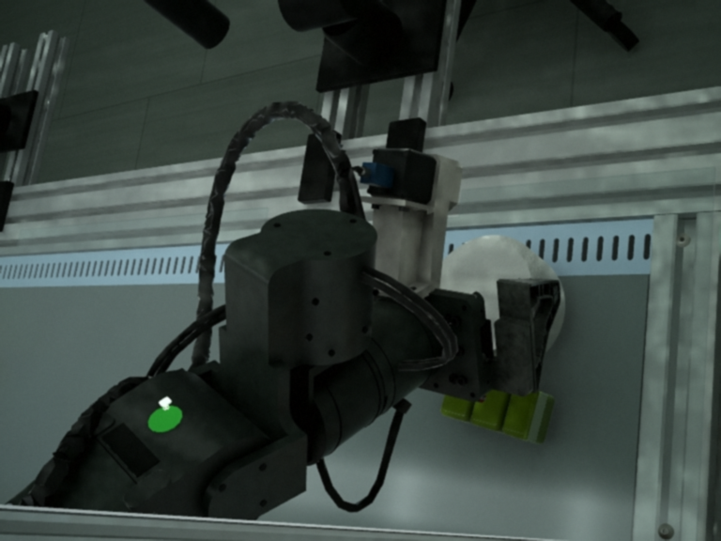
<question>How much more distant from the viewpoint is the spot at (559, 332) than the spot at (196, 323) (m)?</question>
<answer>0.131</answer>
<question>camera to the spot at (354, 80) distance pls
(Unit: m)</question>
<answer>0.776</answer>
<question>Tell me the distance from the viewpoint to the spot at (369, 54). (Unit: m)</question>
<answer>0.750</answer>
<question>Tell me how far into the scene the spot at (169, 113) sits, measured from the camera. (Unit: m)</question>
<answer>2.229</answer>
